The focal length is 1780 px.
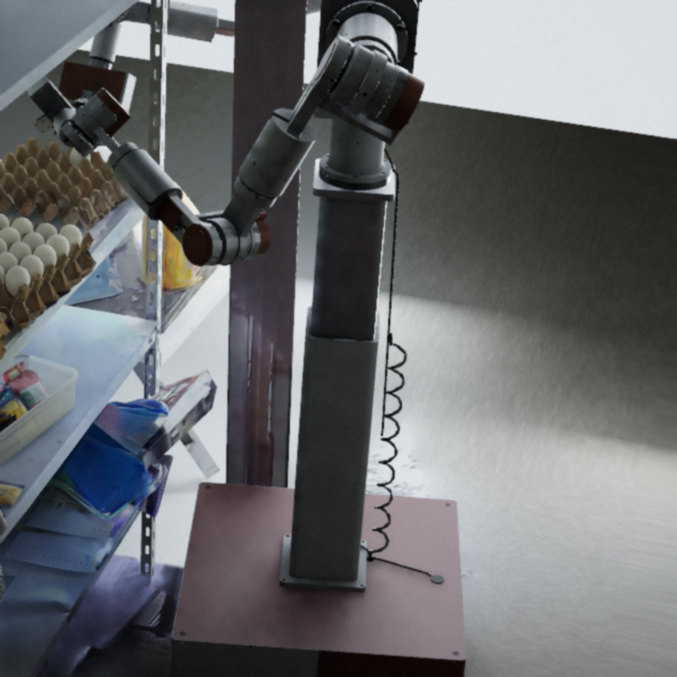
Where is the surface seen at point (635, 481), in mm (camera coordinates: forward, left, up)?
(4690, -782, -378)

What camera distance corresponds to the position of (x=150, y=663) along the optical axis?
3877 mm

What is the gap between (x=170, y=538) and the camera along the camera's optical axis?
14.124 feet

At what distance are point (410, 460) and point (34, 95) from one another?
1835 millimetres

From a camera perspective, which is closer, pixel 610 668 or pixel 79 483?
pixel 79 483

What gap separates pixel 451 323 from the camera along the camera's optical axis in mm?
5431

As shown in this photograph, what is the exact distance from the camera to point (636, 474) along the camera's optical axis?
4724 millimetres

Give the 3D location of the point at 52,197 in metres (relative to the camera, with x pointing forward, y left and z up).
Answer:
(3.536, 0.568, 0.280)

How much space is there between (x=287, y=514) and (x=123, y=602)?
47.2 cm

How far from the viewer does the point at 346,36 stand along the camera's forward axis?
9.541ft

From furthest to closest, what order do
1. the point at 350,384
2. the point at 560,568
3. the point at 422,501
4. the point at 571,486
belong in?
the point at 571,486
the point at 560,568
the point at 422,501
the point at 350,384

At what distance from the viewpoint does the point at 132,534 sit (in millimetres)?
4310

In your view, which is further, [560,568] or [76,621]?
[560,568]

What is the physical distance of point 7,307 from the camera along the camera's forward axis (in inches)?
120.31

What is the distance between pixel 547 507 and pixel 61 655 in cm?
134.4

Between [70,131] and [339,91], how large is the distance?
55.3 cm

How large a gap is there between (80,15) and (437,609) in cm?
138.1

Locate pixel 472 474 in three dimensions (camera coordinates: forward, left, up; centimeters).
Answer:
(466.6, -35.1, -35.6)

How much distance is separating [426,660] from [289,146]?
3.775 ft

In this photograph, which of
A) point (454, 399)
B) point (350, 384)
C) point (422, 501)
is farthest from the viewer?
point (454, 399)

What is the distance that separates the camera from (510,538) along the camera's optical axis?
14.466ft

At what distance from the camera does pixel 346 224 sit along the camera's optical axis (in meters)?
3.301

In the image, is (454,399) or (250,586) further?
(454,399)
